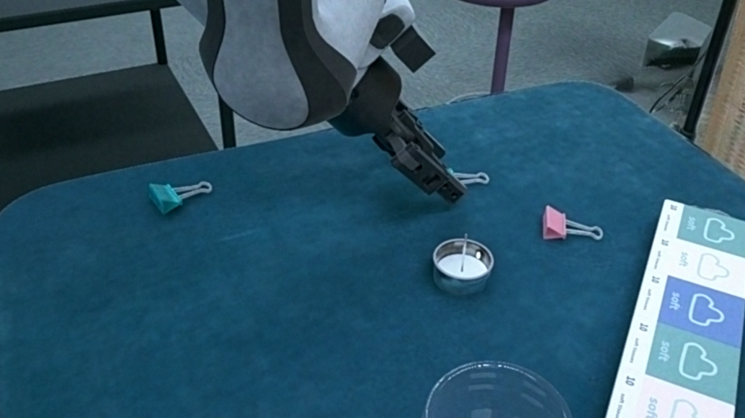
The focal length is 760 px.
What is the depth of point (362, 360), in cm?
56.8
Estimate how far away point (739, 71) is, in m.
1.311
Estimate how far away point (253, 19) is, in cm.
42.7
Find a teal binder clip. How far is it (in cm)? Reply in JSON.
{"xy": [165, 204], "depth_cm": 70.9}
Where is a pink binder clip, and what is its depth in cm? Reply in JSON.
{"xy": [558, 226], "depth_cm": 69.9}
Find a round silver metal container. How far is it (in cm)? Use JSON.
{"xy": [451, 270], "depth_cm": 64.7}
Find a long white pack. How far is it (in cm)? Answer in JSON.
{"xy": [657, 410], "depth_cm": 50.7}
